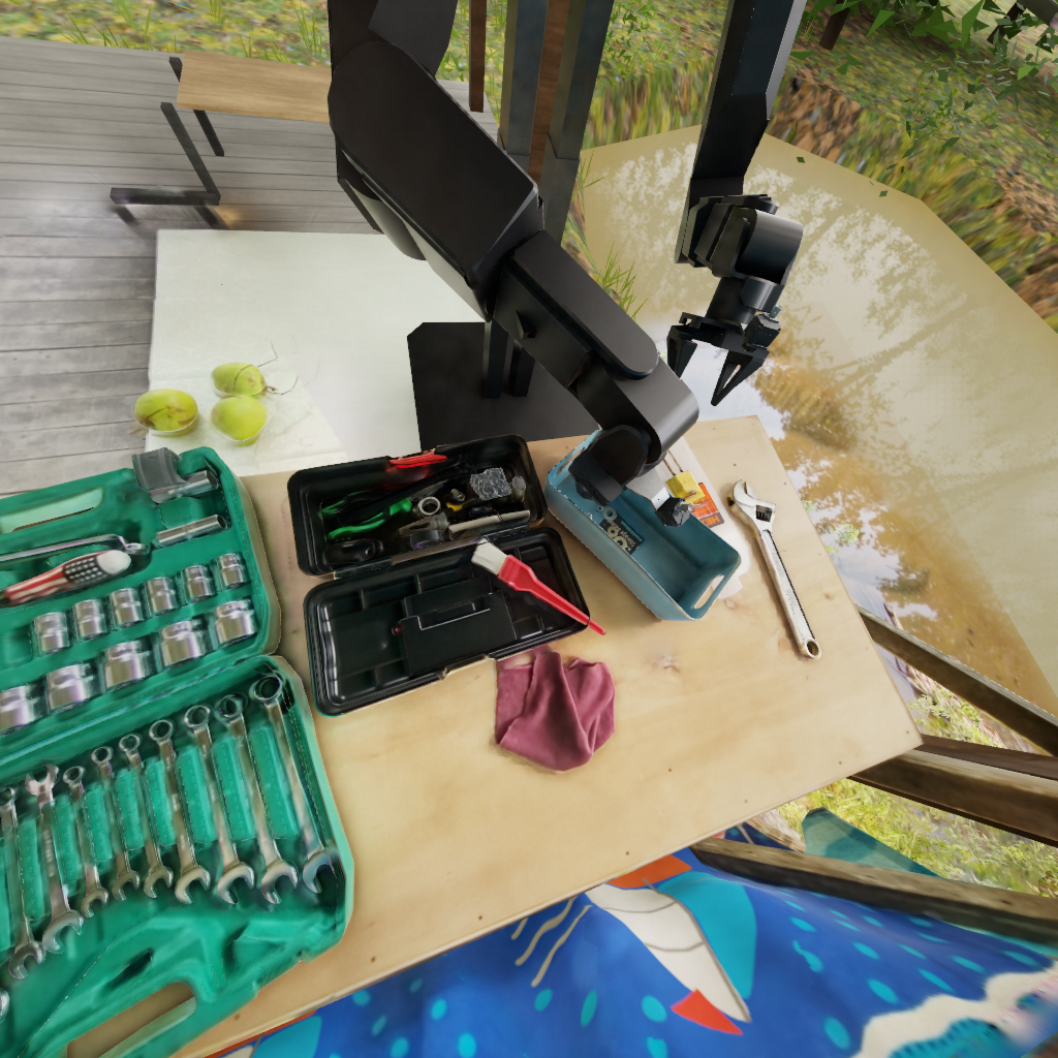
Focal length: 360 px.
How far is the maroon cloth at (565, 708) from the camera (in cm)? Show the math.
Real size ≈ 15.4 cm
Edges: (496, 707), (613, 710)
Size in pixels = √((613 − 496)² + (710 − 707)²) = 117 px
Depth = focal length × real size / size in pixels = 360 × 15.4 / 117 = 47.4 cm
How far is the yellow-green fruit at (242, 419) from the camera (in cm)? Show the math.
Real size ≈ 15.6 cm
Edges: (242, 395), (242, 439)
Size in pixels = 439 − 395 = 44 px
Depth = focal length × real size / size in pixels = 360 × 15.6 / 44 = 127.6 cm
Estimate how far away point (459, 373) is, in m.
1.232
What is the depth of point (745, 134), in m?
0.541
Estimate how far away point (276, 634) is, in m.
0.429
